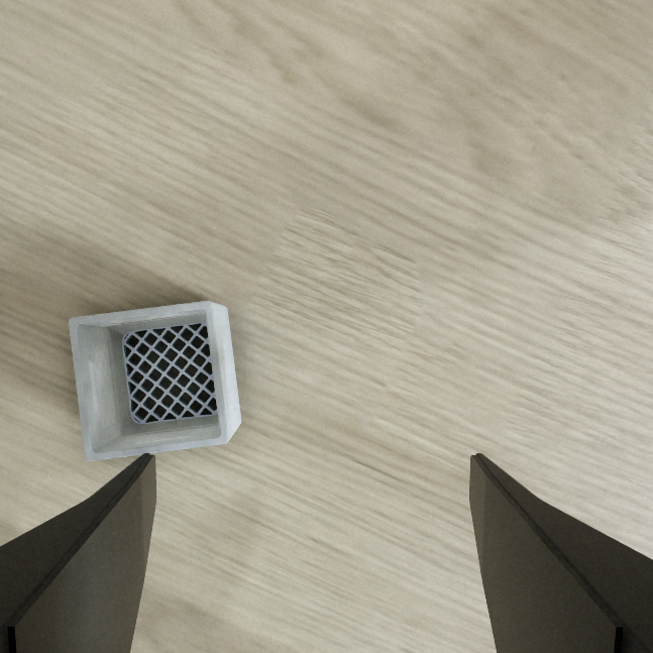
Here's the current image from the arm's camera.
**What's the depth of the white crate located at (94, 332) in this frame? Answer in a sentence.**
The depth at the white crate located at (94, 332) is 0.197 meters.

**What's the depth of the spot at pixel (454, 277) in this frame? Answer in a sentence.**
The depth at the spot at pixel (454, 277) is 0.225 meters.

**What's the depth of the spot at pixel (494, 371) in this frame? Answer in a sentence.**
The depth at the spot at pixel (494, 371) is 0.225 meters.

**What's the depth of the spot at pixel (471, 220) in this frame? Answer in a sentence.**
The depth at the spot at pixel (471, 220) is 0.225 meters.

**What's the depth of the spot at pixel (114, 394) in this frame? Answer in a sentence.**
The depth at the spot at pixel (114, 394) is 0.210 meters.

